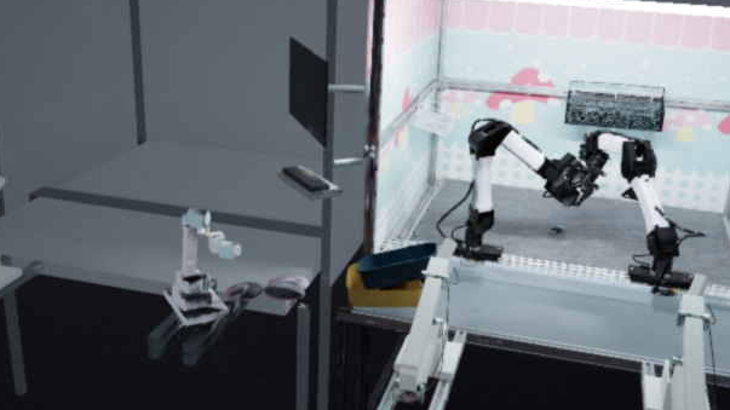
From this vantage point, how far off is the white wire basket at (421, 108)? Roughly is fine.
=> 3.1m
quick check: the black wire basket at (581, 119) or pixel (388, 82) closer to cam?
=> Pixel (388, 82)
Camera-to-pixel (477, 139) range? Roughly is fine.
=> 2.7m
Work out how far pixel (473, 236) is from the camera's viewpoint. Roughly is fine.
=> 2.8m
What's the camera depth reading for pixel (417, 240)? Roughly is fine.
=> 2.9m
